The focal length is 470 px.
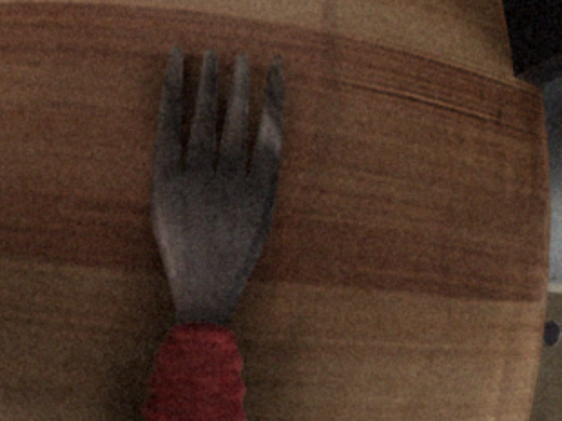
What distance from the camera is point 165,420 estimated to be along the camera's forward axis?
0.241 ft

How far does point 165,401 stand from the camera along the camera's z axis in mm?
75

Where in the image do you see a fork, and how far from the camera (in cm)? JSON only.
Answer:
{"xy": [218, 240], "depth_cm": 9.1}

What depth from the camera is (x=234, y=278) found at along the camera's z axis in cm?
8.8

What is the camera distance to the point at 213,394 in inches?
3.00

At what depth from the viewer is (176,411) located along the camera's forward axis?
0.074 metres

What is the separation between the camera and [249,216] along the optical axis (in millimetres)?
93

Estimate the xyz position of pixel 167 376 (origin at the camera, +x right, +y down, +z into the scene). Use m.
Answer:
(-0.019, 0.029, 0.076)

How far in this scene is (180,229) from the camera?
90 millimetres

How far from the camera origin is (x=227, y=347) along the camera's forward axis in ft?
0.266
